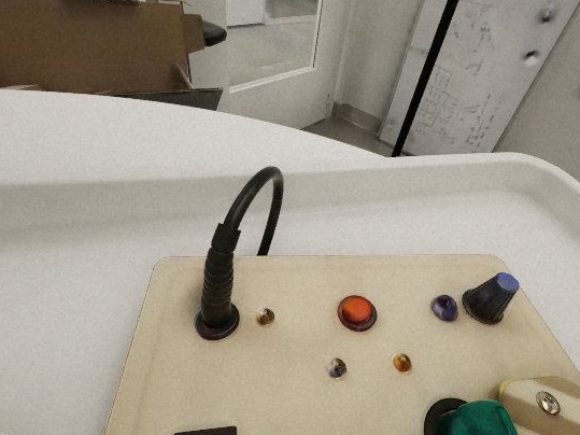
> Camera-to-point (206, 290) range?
95 mm
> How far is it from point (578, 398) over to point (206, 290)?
121 mm
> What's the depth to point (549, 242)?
195 mm
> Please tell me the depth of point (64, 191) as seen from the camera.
160 mm
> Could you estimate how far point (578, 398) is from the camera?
90 mm
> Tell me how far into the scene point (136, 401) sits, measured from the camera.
89 mm
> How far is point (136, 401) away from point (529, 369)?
125 mm
